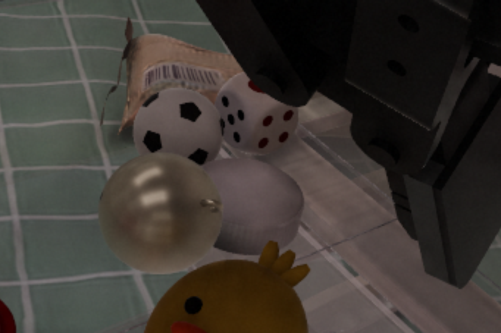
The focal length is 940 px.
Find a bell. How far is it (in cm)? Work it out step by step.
Pixel: (178, 211)
Endpoints: (98, 213), (222, 213)
Span in pixels = 222 - 98 = 124 px
Physical span ≈ 2.8 cm
Depth = focal length * physical span / span in pixels = 940 * 2.8 / 124 = 21.2 cm
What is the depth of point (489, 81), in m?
0.145
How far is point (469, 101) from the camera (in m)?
0.137
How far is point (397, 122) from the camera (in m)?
0.125
